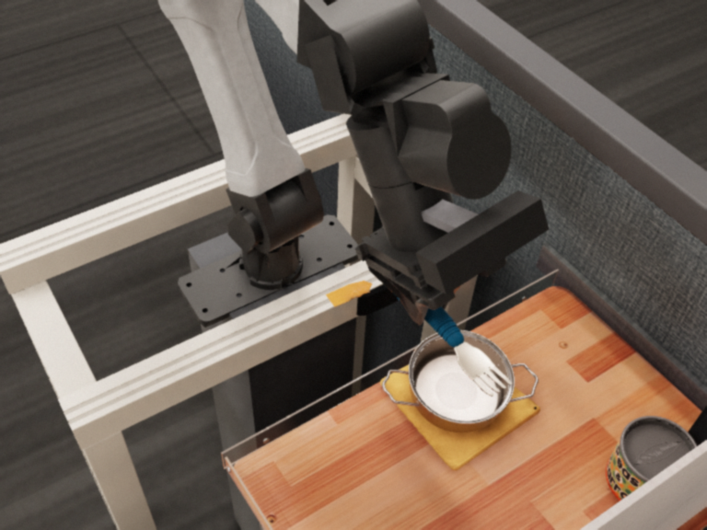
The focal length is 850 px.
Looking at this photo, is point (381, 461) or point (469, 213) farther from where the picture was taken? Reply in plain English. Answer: Point (381, 461) lies farther out.
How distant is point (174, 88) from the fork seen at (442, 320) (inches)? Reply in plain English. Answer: Approximately 68.7 in.
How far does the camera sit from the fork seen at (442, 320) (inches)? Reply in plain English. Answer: Approximately 28.4 in.
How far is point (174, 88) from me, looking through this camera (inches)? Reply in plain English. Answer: Point (174, 88) sits about 90.1 in away.
